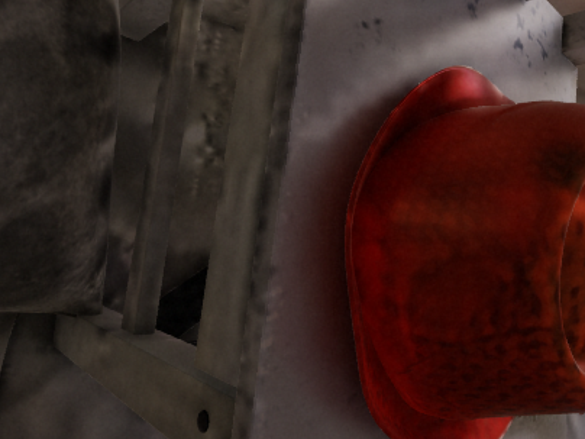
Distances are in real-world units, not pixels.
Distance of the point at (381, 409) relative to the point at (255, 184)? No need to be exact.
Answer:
0.10 metres
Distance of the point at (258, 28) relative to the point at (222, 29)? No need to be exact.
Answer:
0.31 metres
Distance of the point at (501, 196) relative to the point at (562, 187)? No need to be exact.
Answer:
0.02 metres
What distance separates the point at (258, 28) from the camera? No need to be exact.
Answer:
0.21 metres
